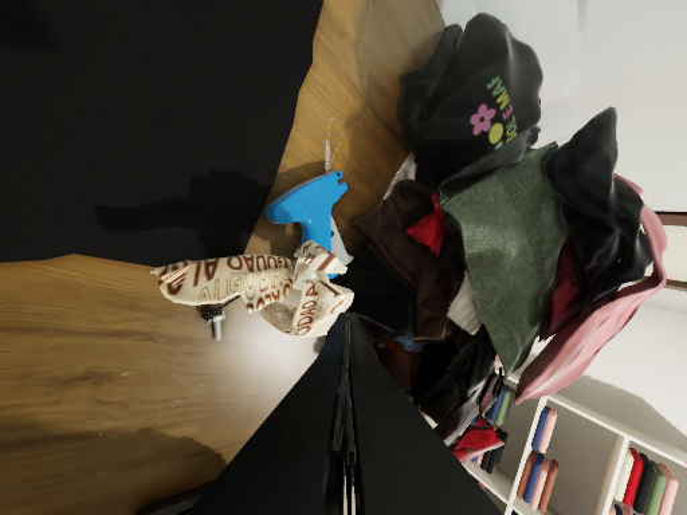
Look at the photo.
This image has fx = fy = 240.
viewer distance to the dark brown garment seen at (401,258): 0.349m
the cream printed cloth seen at (240,271) / the green garment seen at (513,267) distance: 0.284m
the pink garment seen at (584,329) depth (from camera): 0.244m
nearest pick (the green garment seen at (513,267), the cream printed cloth seen at (240,271)): the cream printed cloth
the black printed garment seen at (485,71) camera range: 0.263m
farther from lens, the surface at (2,212) or the surface at (667,71): the surface at (667,71)
farthest of the surface at (121,508) and the surface at (159,110): the surface at (121,508)
sensor-to-surface at (113,203) distance: 0.176m
